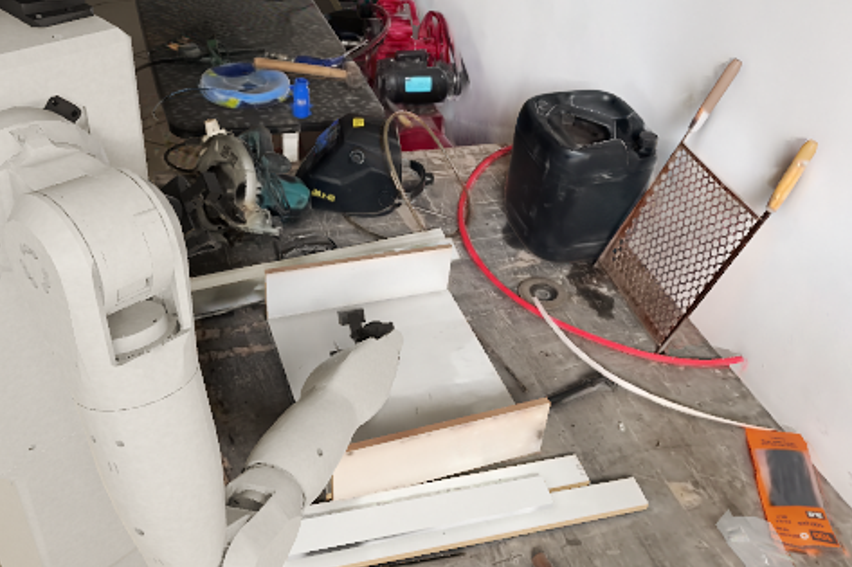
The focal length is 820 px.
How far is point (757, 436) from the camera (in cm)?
167.5
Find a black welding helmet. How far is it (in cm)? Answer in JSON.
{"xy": [353, 150], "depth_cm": 196.0}
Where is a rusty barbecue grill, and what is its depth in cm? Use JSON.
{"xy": [786, 180], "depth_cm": 159.3}
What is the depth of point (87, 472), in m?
1.032
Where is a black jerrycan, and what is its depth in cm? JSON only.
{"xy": [573, 195], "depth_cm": 189.0}
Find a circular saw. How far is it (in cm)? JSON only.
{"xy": [249, 200], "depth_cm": 181.5}
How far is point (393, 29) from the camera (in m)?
2.852
